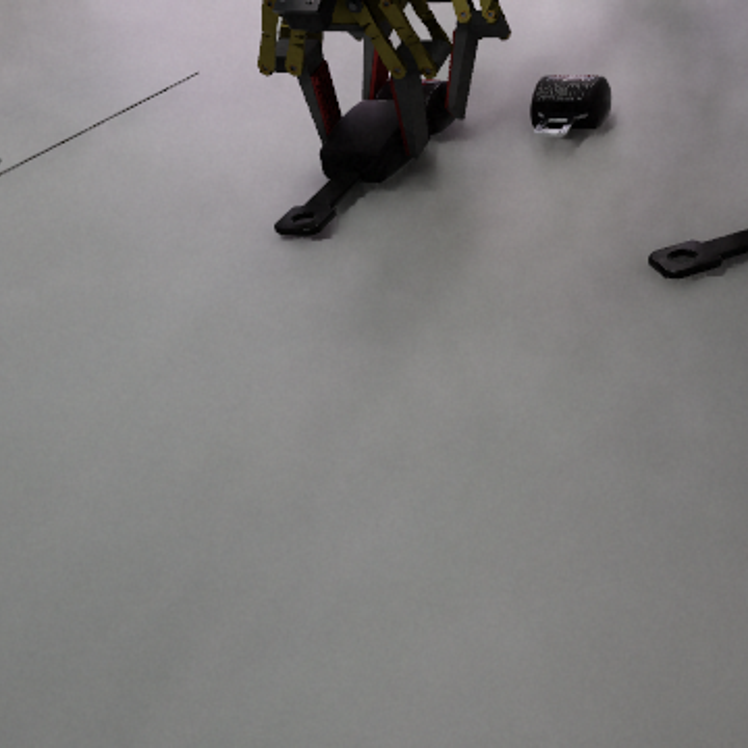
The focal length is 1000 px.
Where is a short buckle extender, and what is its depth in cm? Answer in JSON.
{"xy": [591, 104], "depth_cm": 68.4}
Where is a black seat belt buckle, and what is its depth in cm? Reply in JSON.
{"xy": [364, 127], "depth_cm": 64.3}
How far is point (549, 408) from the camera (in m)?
0.410
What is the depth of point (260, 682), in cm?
29.7
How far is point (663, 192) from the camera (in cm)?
59.7
